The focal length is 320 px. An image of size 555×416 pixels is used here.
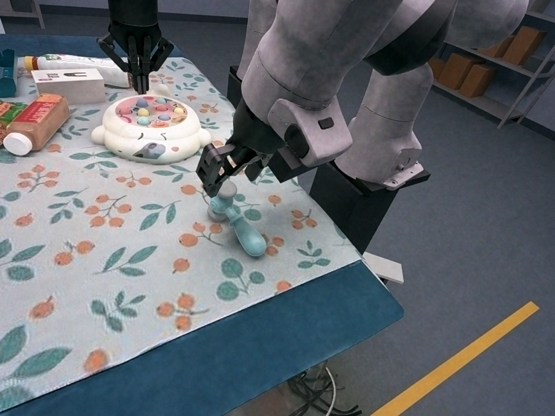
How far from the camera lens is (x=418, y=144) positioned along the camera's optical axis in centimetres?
70.9

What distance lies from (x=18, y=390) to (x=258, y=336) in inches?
9.76

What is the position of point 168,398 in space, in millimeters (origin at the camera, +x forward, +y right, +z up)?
(338, -114, -199)

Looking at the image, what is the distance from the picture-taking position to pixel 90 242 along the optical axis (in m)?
0.462

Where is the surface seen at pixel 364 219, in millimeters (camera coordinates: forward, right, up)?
(766, 206, -28)

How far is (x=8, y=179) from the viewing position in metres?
0.522

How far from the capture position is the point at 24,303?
0.380 m

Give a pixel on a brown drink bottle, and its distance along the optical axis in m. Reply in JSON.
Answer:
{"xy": [39, 112], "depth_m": 0.597}

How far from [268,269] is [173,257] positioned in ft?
0.460

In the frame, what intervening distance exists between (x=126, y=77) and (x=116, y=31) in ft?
0.985

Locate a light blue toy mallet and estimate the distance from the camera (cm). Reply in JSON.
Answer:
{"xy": [223, 201], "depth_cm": 50.1}

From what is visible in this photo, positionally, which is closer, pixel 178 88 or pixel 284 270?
pixel 284 270

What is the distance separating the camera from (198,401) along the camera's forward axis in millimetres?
341

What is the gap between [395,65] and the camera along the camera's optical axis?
13.30 inches

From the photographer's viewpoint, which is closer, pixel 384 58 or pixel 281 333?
pixel 384 58

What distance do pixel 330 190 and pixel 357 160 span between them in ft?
0.356

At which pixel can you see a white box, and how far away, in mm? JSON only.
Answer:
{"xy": [88, 81], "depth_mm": 704}

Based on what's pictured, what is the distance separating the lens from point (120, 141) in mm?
604

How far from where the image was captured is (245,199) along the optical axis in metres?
0.595

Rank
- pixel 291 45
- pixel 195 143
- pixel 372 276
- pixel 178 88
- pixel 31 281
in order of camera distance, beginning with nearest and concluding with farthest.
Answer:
pixel 291 45 < pixel 31 281 < pixel 372 276 < pixel 195 143 < pixel 178 88
